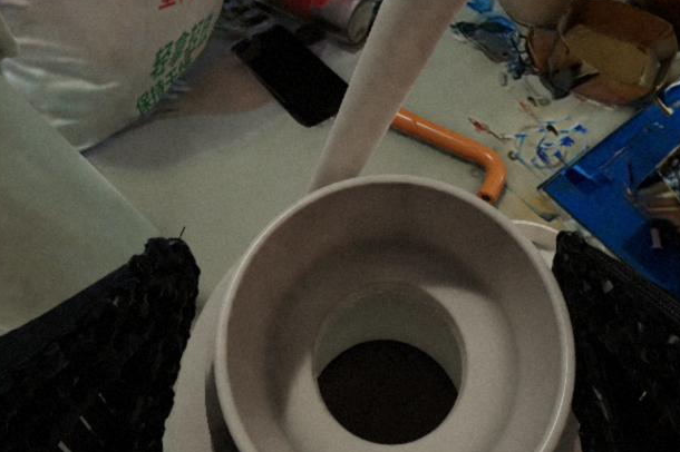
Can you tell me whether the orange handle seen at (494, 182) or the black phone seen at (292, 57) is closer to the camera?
The orange handle.

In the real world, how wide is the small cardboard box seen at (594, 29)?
Approximately 5.6 inches.

